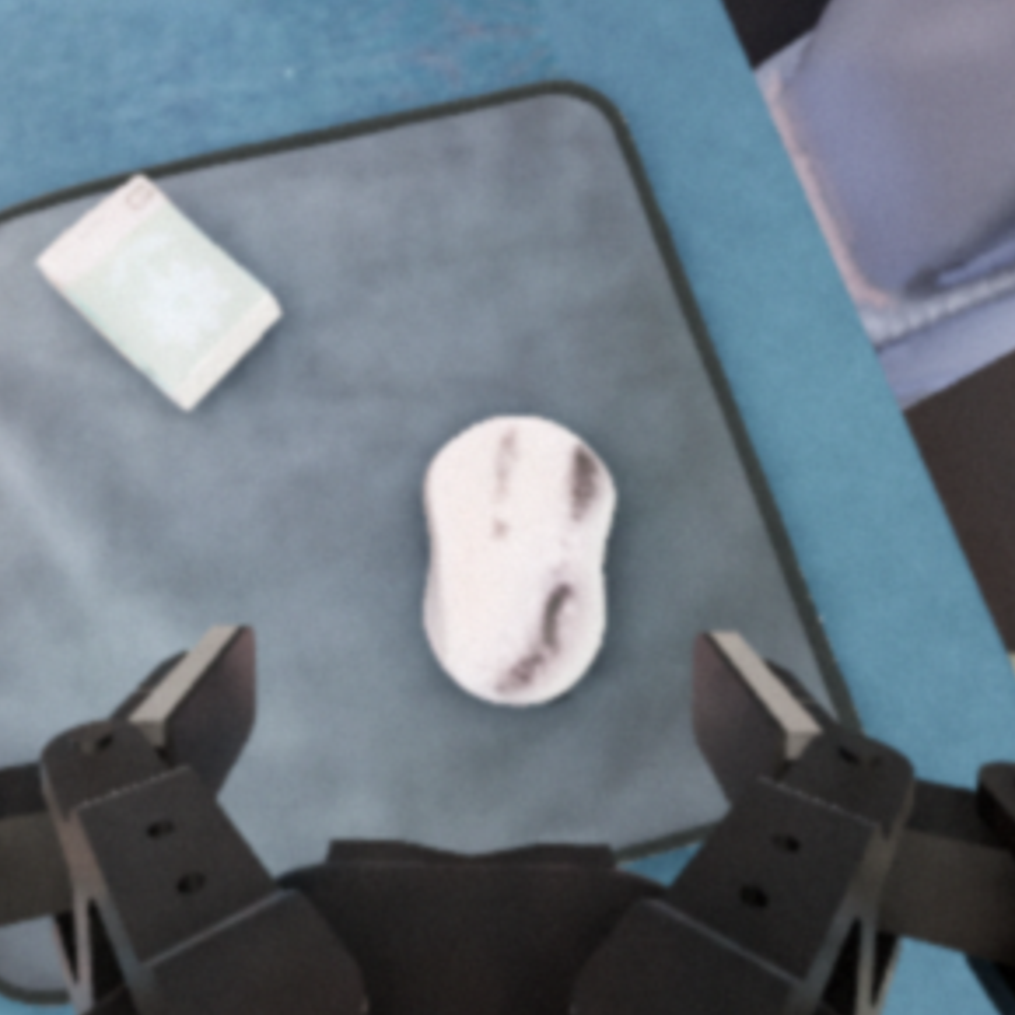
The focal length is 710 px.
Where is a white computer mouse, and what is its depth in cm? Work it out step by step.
Position in the image: (488, 523)
Endpoints: (519, 416), (519, 702)
Size in pixels = 702 − 416 = 286 px
Real size ≈ 9.6 cm
Depth = focal length × real size / size in pixels = 710 × 9.6 / 286 = 23.8 cm
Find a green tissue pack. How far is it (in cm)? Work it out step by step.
Position in the image: (120, 288)
Endpoints: (84, 217), (235, 360)
Size in pixels = √((235 − 84)² + (360 − 217)²) = 208 px
Real size ≈ 8.4 cm
Depth = focal length × real size / size in pixels = 710 × 8.4 / 208 = 28.7 cm
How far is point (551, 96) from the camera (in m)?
0.316
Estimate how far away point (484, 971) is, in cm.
6.2
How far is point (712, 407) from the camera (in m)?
0.270
